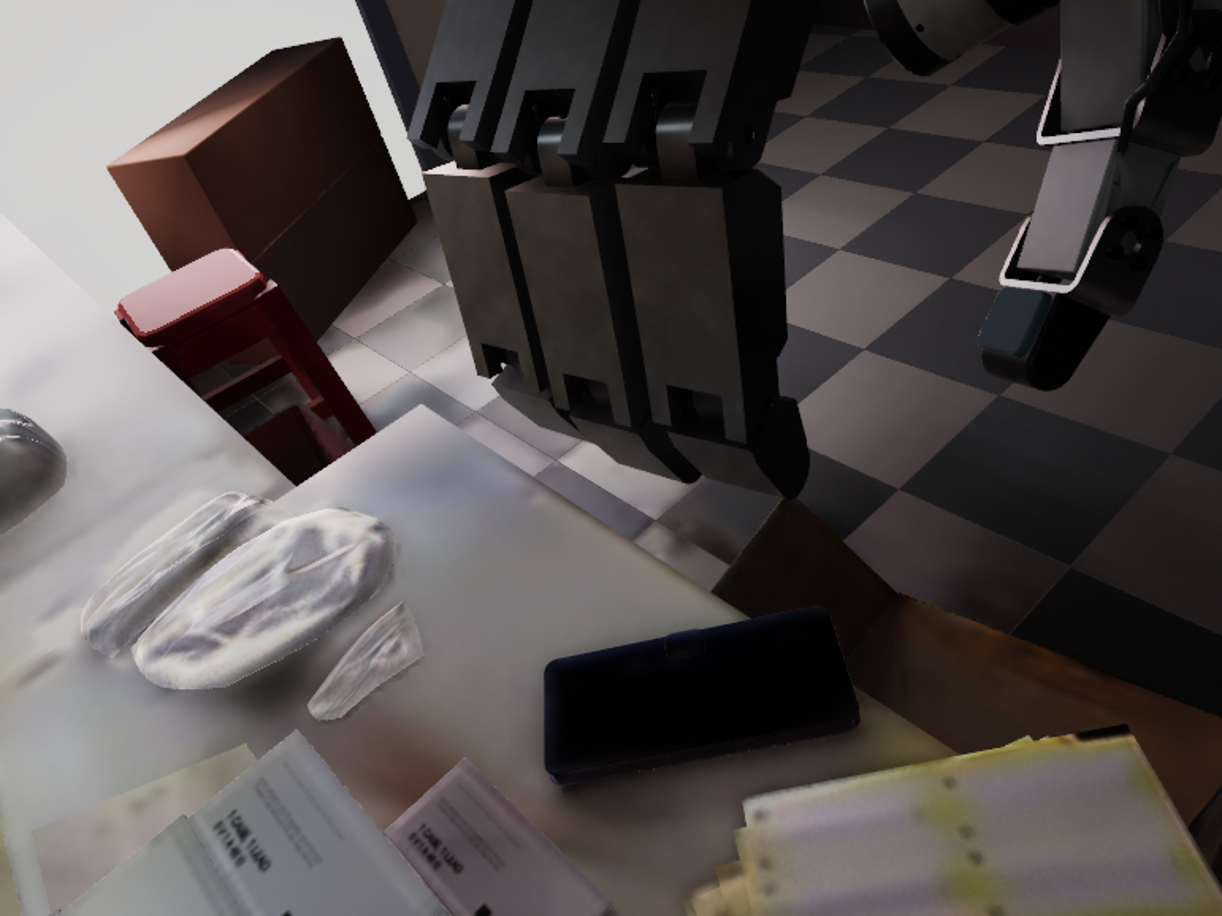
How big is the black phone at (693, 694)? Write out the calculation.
Real size: about 17.0 cm
Edges: (543, 723), (846, 666)
Size in the image = sqrt((846 - 543)^2 + (723 - 666)^2) = 308 px
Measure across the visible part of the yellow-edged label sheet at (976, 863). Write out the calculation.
Real size: about 18.9 cm
Edges: (762, 905), (1185, 824)
Size in the image = sqrt((1185 - 762)^2 + (905 - 824)^2) = 431 px
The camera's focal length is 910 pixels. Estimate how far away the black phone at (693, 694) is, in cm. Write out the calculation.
Depth = focal length * real size / size in the image = 910 * 17.0 / 308 = 50.2 cm
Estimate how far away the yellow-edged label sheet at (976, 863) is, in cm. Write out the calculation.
Depth = focal length * real size / size in the image = 910 * 18.9 / 431 = 39.9 cm
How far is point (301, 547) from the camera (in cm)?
67.3
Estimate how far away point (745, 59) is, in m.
0.170
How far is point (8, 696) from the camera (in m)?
0.661
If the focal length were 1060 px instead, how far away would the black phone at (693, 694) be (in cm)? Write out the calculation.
Depth = focal length * real size / size in the image = 1060 * 17.0 / 308 = 58.5 cm
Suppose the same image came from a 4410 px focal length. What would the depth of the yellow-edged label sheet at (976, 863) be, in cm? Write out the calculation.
Depth = focal length * real size / size in the image = 4410 * 18.9 / 431 = 193.4 cm
